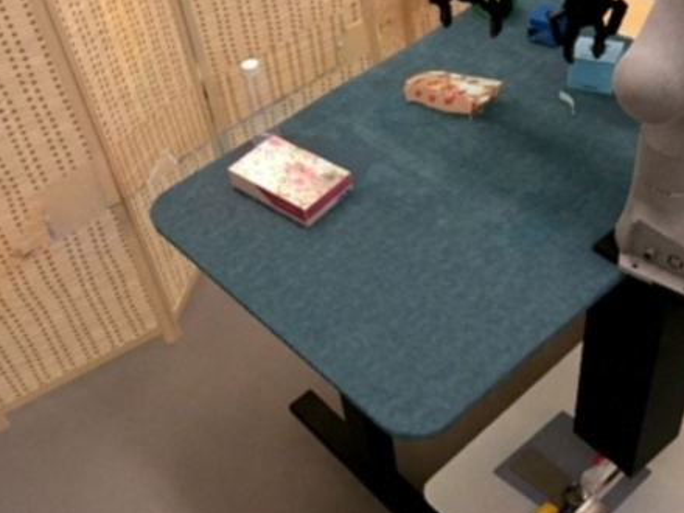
Given the spot at (667, 61) and the clear plastic bottle seen at (258, 92), the farther one from the lens is the clear plastic bottle seen at (258, 92).
Given the spot at (454, 451) and the spot at (195, 291), the farther one from the lens is the spot at (195, 291).
A string stretched from the spot at (137, 372) to the clear plastic bottle seen at (258, 92) would measure 1.00 m.
The camera's distance to the spot at (187, 394) comes out to 2.17 m.
